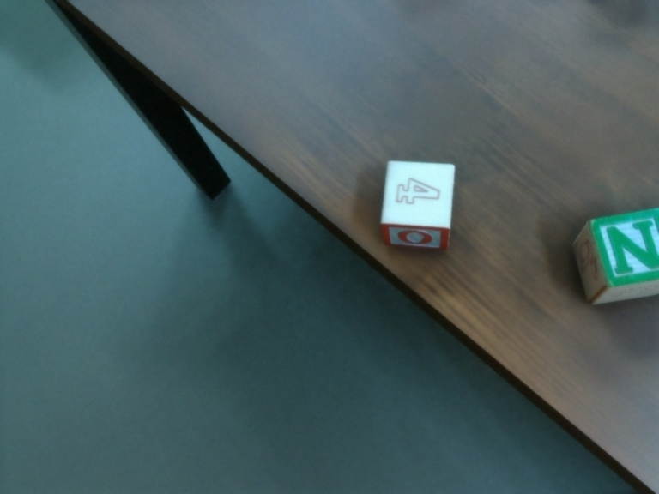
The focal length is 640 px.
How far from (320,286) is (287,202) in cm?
16.5

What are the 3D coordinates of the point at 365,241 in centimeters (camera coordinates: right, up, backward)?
(1.7, 0.3, -30.7)

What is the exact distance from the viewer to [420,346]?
40.27 inches

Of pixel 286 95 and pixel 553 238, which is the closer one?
pixel 553 238

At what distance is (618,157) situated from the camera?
0.304m

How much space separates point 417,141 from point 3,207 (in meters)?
1.111

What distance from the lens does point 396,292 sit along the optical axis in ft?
3.466

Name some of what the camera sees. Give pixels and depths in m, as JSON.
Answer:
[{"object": "white block", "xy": [413, 188], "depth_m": 0.281}]

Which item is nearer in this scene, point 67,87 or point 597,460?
point 597,460

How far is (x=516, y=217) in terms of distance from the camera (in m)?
0.301

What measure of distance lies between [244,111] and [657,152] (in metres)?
0.205

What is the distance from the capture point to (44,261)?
1.165 metres

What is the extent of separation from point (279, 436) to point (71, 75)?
0.826 metres

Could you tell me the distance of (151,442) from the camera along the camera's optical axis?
1.033 m

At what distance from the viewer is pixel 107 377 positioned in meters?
1.078

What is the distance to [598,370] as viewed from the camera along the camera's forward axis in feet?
0.900

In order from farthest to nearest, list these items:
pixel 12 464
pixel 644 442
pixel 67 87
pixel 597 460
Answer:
pixel 67 87
pixel 12 464
pixel 597 460
pixel 644 442

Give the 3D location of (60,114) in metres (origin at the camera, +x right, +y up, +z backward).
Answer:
(-0.529, 0.261, -1.264)
